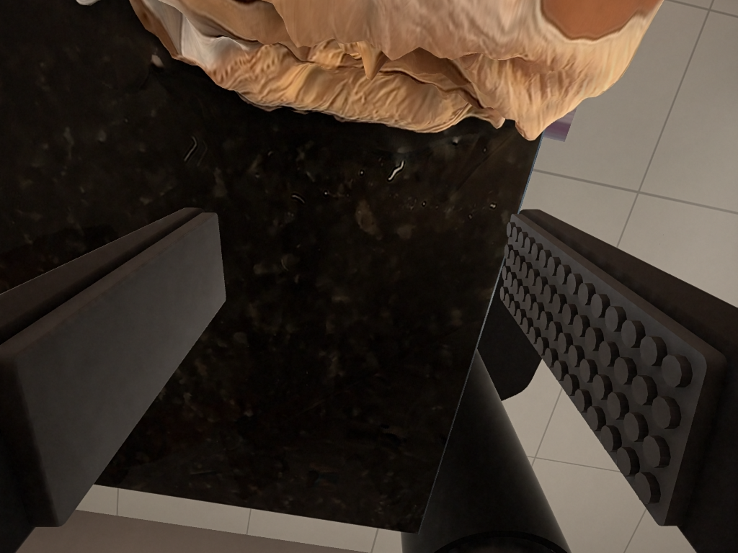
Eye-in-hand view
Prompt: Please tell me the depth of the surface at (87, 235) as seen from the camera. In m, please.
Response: Depth: 0.221 m.

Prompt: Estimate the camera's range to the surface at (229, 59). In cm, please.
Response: I'd estimate 17.6 cm.

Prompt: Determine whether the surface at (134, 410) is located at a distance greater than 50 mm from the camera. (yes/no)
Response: yes

